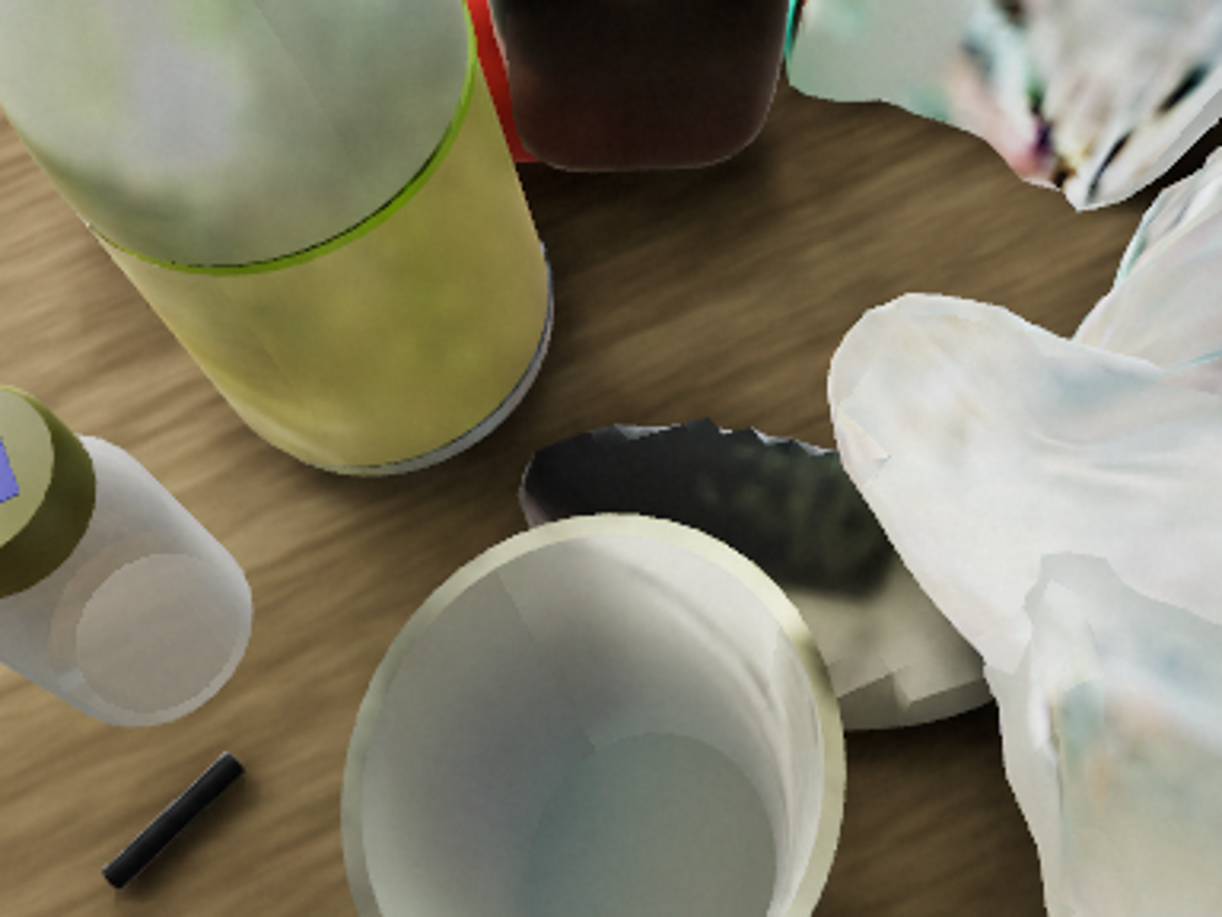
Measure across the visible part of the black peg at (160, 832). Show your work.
True size ≈ 3.2 cm
Edges: (108, 883), (235, 761)
Size in pixels = √((235 - 108)² + (883 - 761)²) = 176 px
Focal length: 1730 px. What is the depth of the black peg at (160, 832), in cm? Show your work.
Distance from the camera = focal length · true size / size in pixels = 1730 · 3.2 / 176 = 31.5 cm
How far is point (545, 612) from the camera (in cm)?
27.5
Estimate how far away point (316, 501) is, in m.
0.357
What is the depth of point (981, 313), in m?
0.280
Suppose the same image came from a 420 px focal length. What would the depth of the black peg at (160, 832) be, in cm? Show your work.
Distance from the camera = focal length · true size / size in pixels = 420 · 3.2 / 176 = 7.6 cm
